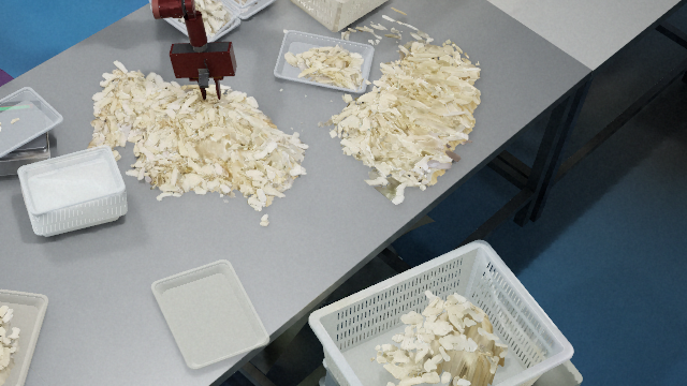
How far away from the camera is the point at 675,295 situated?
13.050 ft

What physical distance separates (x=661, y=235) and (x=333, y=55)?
1.469m

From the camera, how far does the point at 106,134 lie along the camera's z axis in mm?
3147

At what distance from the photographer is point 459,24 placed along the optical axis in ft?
11.868

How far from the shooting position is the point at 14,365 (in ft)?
8.776

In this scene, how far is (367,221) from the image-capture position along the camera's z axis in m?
3.067

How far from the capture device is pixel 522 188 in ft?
13.092

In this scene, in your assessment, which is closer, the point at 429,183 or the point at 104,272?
the point at 104,272

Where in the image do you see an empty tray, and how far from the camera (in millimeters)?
[214, 297], 2858 millimeters

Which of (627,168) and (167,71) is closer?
(167,71)

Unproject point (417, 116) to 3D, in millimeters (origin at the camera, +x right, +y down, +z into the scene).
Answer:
(207, -216, 3270)

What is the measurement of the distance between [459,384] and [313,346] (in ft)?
2.998

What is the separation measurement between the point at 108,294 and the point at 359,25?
1224 mm

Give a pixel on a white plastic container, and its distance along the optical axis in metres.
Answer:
[47,190], 2.894 metres

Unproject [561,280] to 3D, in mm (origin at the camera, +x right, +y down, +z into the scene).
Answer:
(745, 298, 3965)

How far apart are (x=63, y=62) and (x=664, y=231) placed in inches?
85.89

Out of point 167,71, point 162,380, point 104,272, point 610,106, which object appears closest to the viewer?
point 162,380

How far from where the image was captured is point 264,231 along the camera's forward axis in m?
3.009

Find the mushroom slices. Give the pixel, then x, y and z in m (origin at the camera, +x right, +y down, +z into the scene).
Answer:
(461, 340), at (0.293, 0.368, 2.896)

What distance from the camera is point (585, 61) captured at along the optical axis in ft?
11.710
